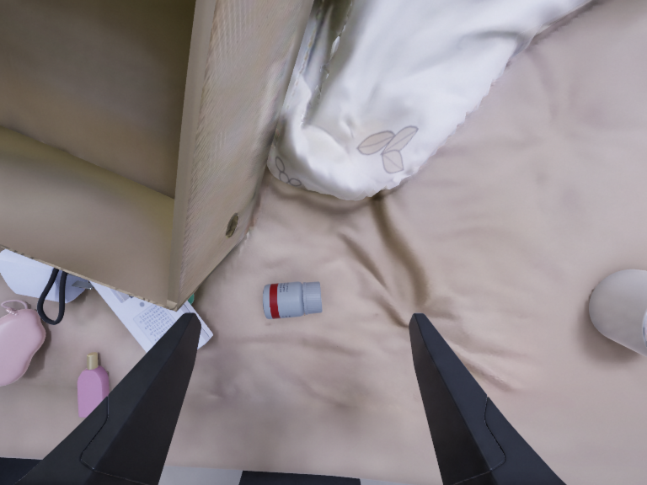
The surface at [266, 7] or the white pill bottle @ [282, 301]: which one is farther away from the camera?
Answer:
the white pill bottle @ [282, 301]
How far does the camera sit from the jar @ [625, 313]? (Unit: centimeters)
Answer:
21.5 centimeters
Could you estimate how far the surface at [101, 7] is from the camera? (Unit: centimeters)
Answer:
17.7 centimeters
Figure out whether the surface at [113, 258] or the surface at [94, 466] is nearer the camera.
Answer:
the surface at [94, 466]
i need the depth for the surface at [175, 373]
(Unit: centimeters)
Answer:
9.8 centimeters
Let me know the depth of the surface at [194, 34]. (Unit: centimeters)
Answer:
9.0 centimeters
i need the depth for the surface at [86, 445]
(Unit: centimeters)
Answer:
7.2 centimeters
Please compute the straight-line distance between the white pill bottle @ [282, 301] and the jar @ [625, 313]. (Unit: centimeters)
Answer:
26.5 centimeters
